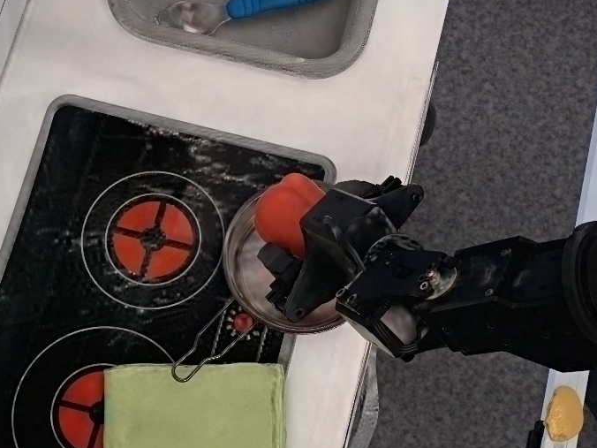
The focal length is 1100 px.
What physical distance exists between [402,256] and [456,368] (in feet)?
2.916

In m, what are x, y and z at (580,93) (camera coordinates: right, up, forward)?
(0.379, 0.176, 1.472)

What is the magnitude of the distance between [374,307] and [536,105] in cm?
101.8

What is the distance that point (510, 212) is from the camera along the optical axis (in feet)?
4.680

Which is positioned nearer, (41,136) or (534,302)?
(534,302)

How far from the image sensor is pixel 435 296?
477mm

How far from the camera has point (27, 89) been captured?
73.9 cm

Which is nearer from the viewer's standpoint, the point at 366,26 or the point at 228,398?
the point at 228,398

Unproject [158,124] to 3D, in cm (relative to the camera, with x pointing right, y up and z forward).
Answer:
(-9.2, 6.5, 72.8)

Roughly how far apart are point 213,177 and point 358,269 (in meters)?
0.206

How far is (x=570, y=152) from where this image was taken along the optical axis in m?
1.449

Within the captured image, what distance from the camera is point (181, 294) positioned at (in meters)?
0.698

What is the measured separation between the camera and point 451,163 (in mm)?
1444

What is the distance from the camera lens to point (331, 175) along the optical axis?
2.360 ft

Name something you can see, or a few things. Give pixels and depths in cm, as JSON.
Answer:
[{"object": "blue-handled spoon", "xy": [243, 4], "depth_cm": 81.6}]

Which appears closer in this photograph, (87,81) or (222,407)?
(222,407)

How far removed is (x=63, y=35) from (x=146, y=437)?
27.6 cm

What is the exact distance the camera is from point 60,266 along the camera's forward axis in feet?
2.304
